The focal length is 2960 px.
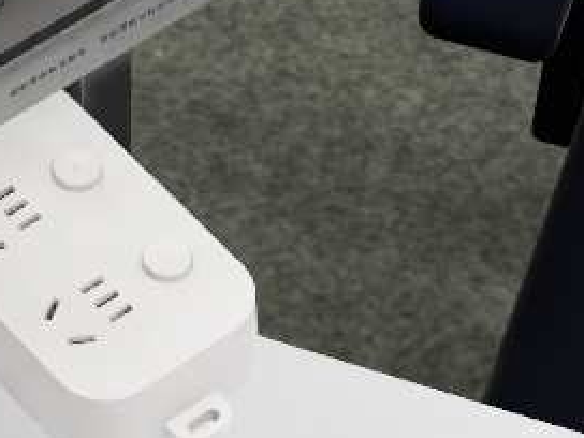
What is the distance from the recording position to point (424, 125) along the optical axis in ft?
6.642

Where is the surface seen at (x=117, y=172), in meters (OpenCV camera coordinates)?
(-0.051, -0.014, 0.867)

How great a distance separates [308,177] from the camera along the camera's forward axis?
6.524 feet

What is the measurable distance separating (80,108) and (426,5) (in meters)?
0.381

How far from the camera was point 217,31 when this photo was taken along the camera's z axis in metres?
2.072

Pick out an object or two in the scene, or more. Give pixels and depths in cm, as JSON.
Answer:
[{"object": "white power strip", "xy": [142, 314], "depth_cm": 83.6}]

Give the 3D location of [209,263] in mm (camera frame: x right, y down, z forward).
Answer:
(-24, 13, 849)

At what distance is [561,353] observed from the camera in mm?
1327

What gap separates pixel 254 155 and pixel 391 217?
0.105 meters

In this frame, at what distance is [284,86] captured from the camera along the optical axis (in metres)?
2.041

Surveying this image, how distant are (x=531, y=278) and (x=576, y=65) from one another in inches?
5.09

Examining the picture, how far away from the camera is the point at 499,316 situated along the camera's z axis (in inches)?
75.60

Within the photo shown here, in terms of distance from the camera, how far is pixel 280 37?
81.52 inches

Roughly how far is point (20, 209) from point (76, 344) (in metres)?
0.054

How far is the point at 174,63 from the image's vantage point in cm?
204.9
